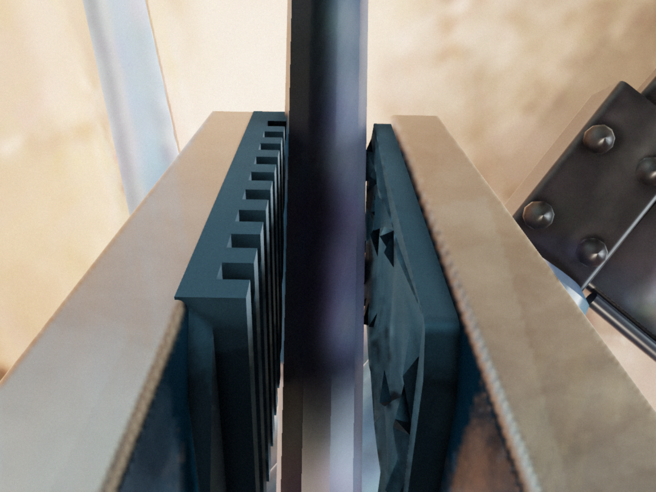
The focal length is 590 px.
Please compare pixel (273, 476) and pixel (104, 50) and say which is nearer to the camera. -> pixel (273, 476)
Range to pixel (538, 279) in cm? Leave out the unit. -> 3.6
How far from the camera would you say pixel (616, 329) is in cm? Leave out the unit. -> 19.5
